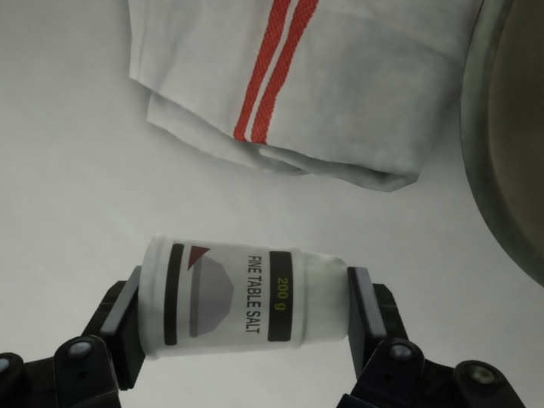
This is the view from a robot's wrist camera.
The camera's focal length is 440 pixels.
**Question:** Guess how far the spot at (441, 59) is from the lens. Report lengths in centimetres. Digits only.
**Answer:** 17.9

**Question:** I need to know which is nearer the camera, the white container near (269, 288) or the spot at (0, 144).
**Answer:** white container near (269, 288)

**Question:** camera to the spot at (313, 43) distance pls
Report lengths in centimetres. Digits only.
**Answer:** 18.2

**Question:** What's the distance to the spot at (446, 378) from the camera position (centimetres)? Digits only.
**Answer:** 11.0

